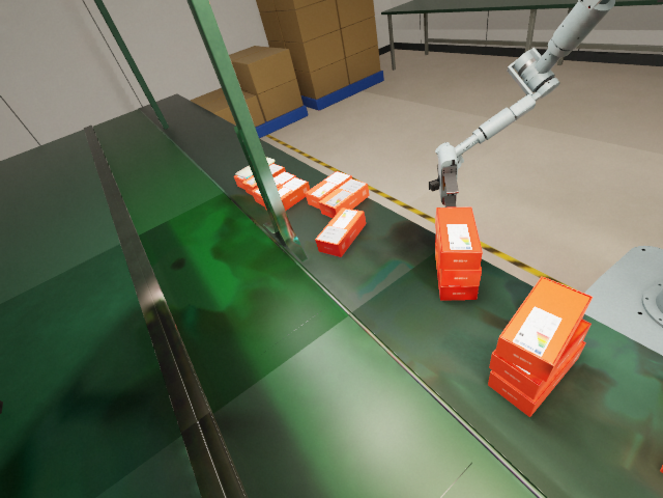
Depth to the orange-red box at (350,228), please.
112 cm
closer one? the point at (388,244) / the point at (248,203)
the point at (388,244)
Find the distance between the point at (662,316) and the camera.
111 cm
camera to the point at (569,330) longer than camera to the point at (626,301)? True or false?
false
